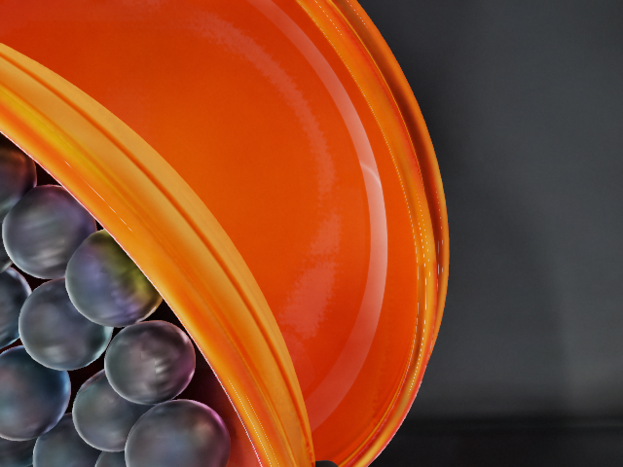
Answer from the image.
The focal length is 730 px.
Distance of the dark round berry located at (163, 359) from the lens? Tell me briefly.
Roughly 13.0 centimeters from the viewpoint.
What's the 3D distance the spot at (597, 225) to the dark round berry located at (163, 359)? Tell me briefly.
Around 11.6 centimeters.
The spot at (537, 323) is how far from the spot at (194, 186)? Tell me briefly.
I'd say 10.1 centimeters.
How much is the distance from the spot at (343, 413) to the spot at (178, 30)? Tell me briefly.
My estimate is 10.0 centimeters.
What's the as-the-crow-flies distance from the spot at (184, 107) to the spot at (374, 158)? Tell me briefly.
5.6 centimeters or so.
Let me know the depth of the spot at (343, 413). Tell me briefly.
About 17.1 centimeters from the camera.
